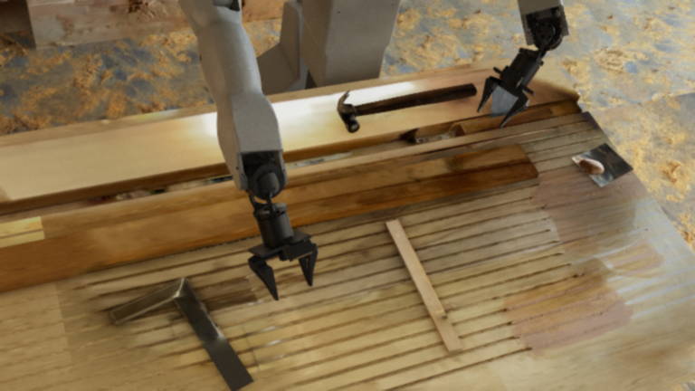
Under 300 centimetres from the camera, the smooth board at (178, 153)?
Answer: yes
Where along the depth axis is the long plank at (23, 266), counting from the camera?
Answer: The camera sees the long plank at (23, 266) at a depth of 155 centimetres.
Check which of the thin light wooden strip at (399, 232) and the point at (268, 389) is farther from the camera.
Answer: Given the thin light wooden strip at (399, 232) and the point at (268, 389), the farther one from the lens is the thin light wooden strip at (399, 232).
